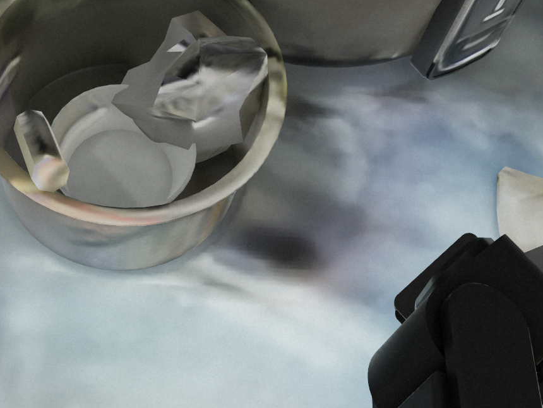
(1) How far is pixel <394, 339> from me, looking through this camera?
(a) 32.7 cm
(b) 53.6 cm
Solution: (b) 53.6 cm
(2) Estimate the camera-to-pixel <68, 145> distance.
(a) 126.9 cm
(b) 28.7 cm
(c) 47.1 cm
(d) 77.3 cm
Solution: (d) 77.3 cm
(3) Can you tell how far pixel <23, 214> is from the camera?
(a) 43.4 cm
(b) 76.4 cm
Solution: (b) 76.4 cm
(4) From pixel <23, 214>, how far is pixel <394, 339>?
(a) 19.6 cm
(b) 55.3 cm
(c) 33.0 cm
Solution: (c) 33.0 cm
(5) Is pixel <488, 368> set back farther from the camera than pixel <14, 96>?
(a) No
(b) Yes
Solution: (a) No
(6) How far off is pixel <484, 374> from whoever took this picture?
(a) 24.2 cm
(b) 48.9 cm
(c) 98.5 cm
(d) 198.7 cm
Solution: (b) 48.9 cm
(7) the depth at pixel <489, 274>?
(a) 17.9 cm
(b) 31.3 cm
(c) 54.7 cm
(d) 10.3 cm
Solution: (c) 54.7 cm
